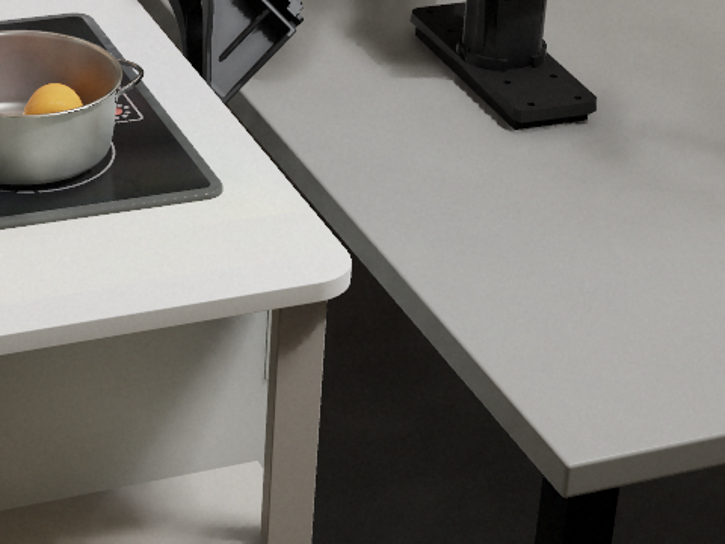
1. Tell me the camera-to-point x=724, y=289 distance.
Approx. 5.1 ft
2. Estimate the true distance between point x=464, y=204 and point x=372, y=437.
Approx. 1.9 ft
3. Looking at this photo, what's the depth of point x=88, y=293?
Approx. 4.2 ft
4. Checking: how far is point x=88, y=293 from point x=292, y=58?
Approx. 2.0 ft
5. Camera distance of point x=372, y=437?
Approx. 7.1 ft
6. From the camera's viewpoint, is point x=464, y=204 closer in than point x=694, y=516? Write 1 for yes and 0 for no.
1
